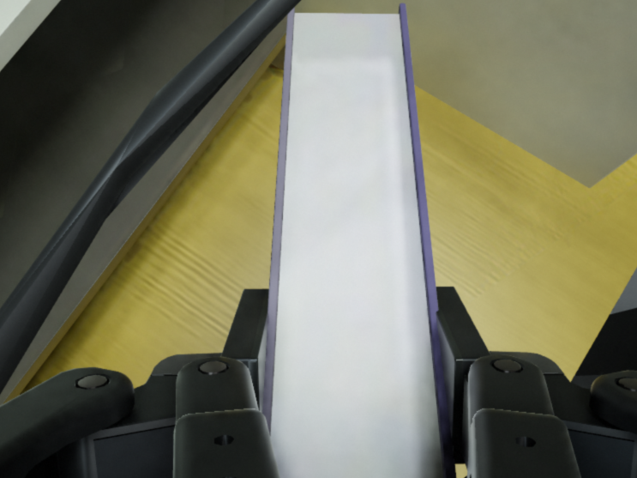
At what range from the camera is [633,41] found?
0.310 m

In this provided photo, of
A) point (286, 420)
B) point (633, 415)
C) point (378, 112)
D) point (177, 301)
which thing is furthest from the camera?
point (177, 301)

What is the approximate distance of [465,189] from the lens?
591 millimetres

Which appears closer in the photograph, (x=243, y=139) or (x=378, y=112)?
(x=378, y=112)

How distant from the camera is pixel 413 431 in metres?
0.126

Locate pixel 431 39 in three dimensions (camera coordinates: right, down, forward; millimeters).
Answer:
(67, -118, 407)

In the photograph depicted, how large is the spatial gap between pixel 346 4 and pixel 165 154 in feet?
0.508

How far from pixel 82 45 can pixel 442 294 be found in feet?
1.348

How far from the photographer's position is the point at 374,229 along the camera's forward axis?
155mm

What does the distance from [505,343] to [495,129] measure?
0.195 metres

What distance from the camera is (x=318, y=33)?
19.8 centimetres

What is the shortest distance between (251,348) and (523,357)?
0.050 metres

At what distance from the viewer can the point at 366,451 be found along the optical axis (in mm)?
124

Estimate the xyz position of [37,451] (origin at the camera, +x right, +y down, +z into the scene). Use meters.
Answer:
(-0.038, 0.029, 0.092)

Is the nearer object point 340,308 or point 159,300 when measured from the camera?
point 340,308

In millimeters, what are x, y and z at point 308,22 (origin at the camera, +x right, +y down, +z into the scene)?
(-3, -63, 201)

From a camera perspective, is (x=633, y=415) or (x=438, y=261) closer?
(x=633, y=415)

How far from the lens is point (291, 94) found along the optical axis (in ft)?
0.596

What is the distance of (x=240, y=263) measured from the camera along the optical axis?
22.75 inches

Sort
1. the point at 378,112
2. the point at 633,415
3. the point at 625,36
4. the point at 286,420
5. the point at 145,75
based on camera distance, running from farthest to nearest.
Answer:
the point at 145,75, the point at 625,36, the point at 378,112, the point at 286,420, the point at 633,415

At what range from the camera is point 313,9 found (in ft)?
1.506

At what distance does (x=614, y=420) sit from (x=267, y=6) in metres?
0.076
